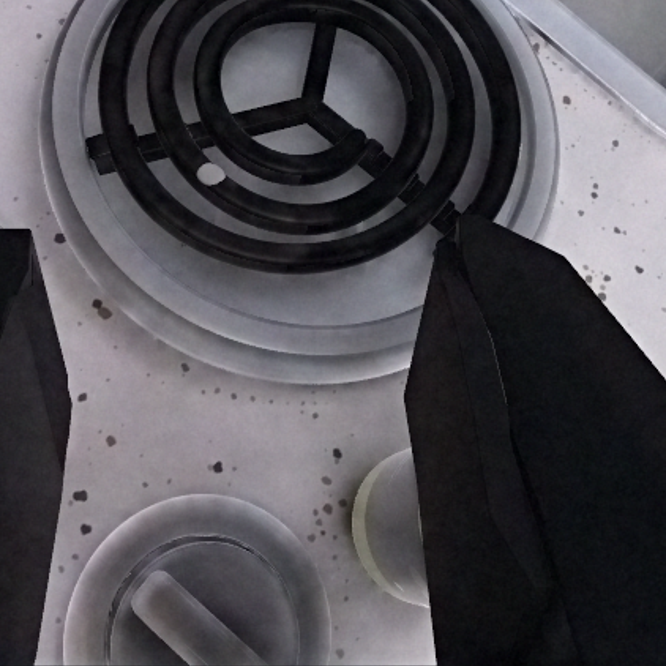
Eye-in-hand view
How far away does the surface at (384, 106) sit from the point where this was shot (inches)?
Roughly 8.2 in.

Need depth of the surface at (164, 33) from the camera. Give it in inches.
Looks like 7.4 in.

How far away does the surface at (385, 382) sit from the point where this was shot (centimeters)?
Maybe 19.9 cm.

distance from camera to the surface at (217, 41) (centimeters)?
Looks like 19.0 cm.

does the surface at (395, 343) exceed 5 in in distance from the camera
Yes

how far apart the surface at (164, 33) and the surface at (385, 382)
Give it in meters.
roughly 0.098 m

